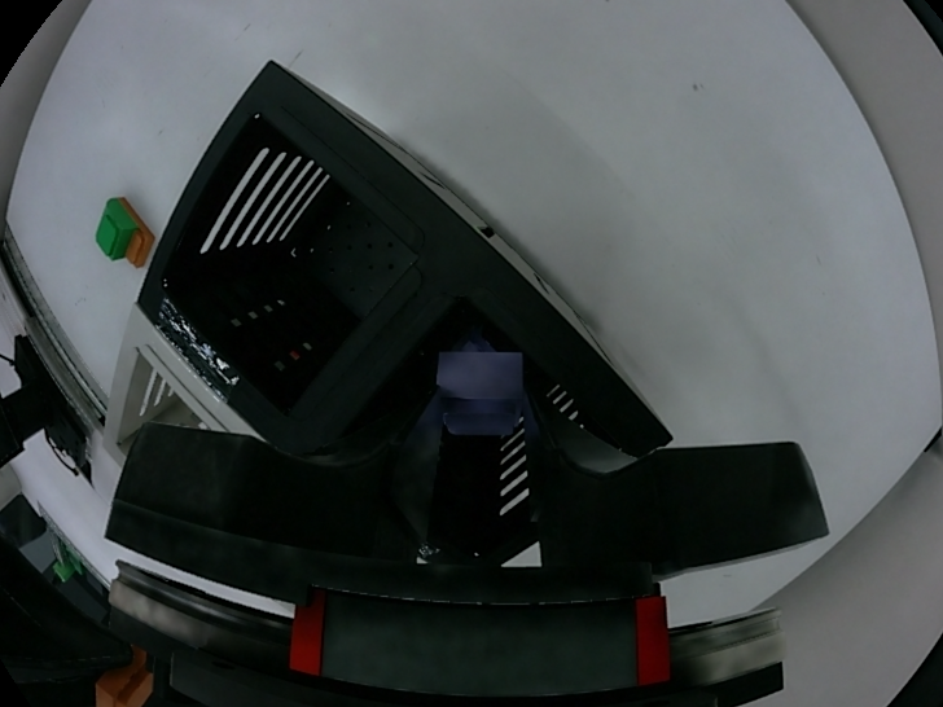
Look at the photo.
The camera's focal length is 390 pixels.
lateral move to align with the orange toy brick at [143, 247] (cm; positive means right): -28.1
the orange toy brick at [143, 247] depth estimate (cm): 21.7
